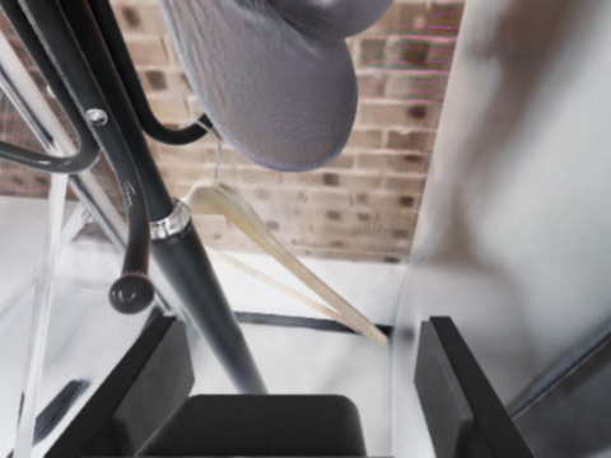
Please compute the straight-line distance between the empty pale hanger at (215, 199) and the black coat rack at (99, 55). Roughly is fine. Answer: Approx. 19 centimeters
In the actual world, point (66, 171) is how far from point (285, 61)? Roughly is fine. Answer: Approx. 24 centimeters
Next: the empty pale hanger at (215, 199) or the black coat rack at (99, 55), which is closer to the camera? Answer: The black coat rack
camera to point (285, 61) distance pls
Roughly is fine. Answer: Approx. 15 centimeters
